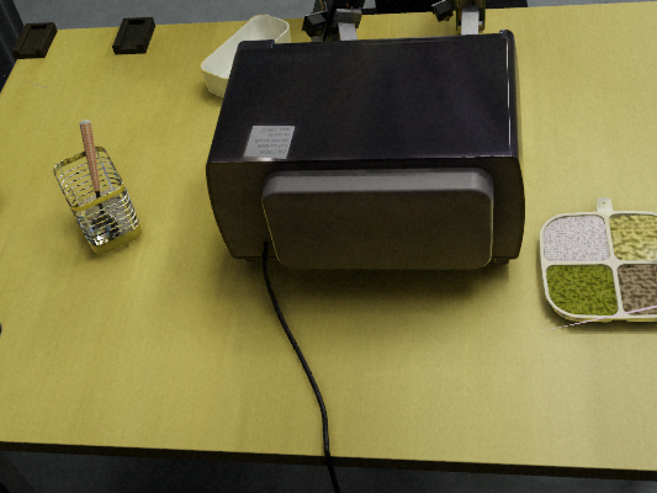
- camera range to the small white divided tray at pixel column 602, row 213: 1.13 m
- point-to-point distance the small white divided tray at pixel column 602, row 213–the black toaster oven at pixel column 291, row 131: 0.41 m
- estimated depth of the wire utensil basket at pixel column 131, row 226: 1.20 m
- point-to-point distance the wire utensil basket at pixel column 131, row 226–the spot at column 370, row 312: 0.35 m
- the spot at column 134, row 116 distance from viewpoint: 1.40 m
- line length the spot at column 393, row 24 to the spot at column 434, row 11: 0.14 m
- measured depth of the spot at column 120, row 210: 1.26 m
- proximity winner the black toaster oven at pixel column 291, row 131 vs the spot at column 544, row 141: the black toaster oven at pixel column 291, row 131
